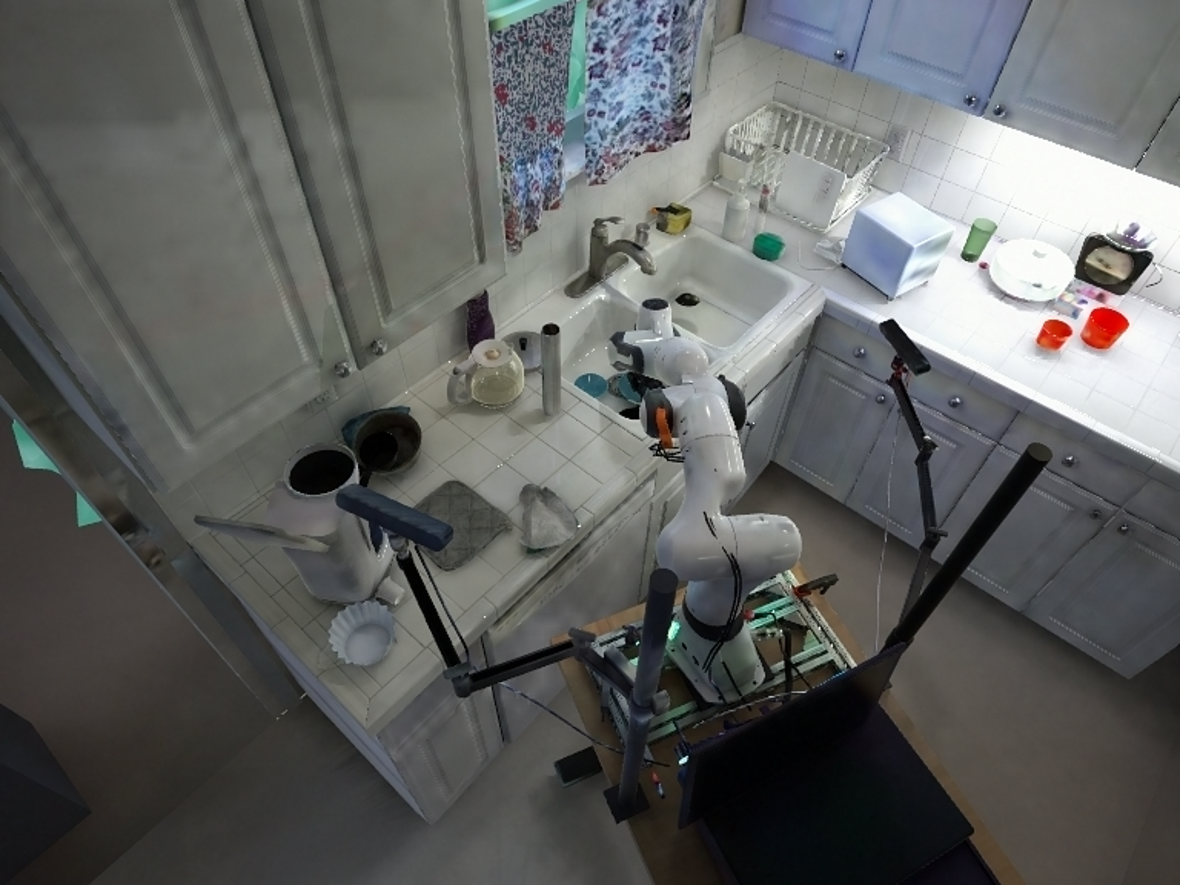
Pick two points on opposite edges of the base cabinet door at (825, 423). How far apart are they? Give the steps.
True size ≈ 30.5 cm
Edge pixels: (791, 407), (872, 446)
Size in the image = √((872 - 791)² + (446 - 407)²) = 90 px
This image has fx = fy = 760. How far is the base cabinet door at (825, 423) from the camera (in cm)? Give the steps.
Depth = focal length · true size / size in the image = 760 · 30.5 / 90 = 257.6 cm
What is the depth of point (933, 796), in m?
1.216
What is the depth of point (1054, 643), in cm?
256.4
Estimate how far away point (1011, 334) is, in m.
2.187
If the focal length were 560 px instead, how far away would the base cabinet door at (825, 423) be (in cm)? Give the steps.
Depth = focal length · true size / size in the image = 560 · 30.5 / 90 = 189.8 cm
